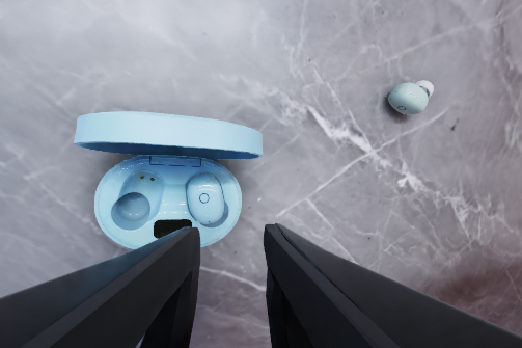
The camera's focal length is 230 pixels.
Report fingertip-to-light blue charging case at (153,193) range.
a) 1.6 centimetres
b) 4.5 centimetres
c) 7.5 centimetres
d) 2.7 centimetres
b
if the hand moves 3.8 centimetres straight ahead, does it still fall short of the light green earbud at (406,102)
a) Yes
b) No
a
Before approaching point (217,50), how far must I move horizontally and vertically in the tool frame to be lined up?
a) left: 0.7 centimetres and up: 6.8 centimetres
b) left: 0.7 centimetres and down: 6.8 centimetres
a
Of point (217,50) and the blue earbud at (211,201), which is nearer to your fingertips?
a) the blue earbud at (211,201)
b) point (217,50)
a
